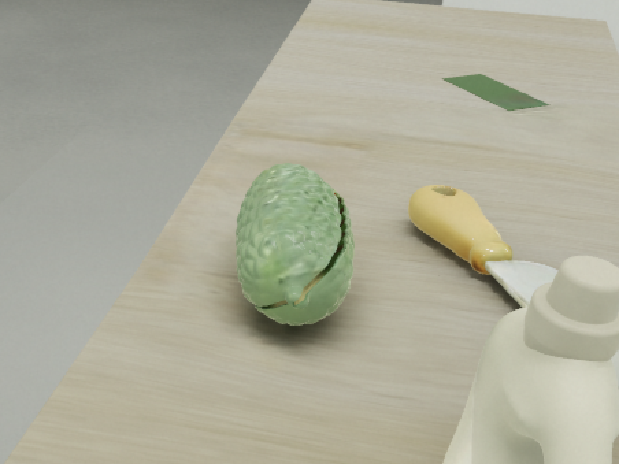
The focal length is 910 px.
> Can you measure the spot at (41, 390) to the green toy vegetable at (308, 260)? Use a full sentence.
A straight line from the spot at (41, 390) to the green toy vegetable at (308, 260) would be 1.283 m long.
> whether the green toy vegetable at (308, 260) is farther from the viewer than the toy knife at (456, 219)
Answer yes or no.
no
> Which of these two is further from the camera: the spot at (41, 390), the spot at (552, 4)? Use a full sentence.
From the camera's viewpoint, the farther of the spot at (41, 390) and the spot at (552, 4) is the spot at (41, 390).
